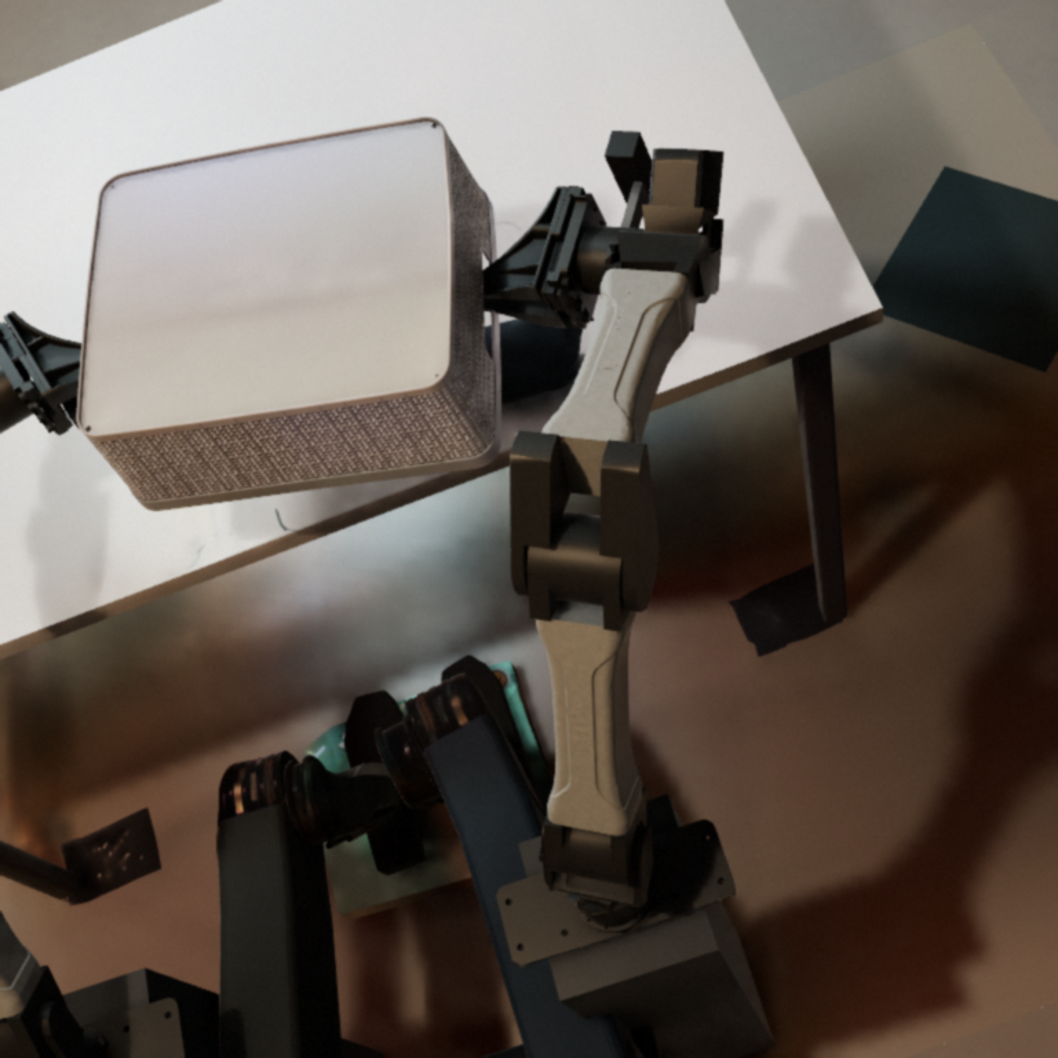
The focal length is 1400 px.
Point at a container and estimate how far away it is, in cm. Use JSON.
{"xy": [167, 342], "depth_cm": 114.8}
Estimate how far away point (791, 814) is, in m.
1.89
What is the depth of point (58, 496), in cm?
144.8
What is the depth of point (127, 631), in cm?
225.8
